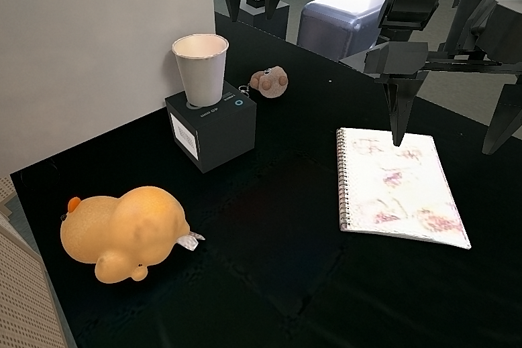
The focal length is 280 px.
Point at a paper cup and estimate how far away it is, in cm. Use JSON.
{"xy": [198, 62], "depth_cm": 35.1}
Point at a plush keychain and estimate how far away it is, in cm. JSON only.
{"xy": [270, 82], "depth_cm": 52.6}
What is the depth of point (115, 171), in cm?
46.2
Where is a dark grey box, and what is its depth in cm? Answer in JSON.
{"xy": [208, 132], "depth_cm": 39.3}
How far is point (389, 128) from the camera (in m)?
0.491
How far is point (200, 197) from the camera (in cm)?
41.8
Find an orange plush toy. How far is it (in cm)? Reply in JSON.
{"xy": [133, 239], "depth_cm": 30.1}
